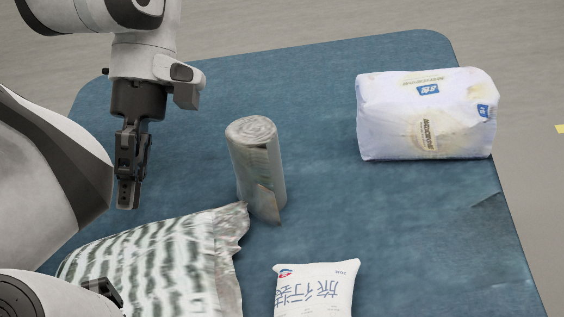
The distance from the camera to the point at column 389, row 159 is 999 mm.
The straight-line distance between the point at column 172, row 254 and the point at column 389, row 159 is 341 mm.
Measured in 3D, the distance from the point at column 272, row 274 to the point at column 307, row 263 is 57 mm.
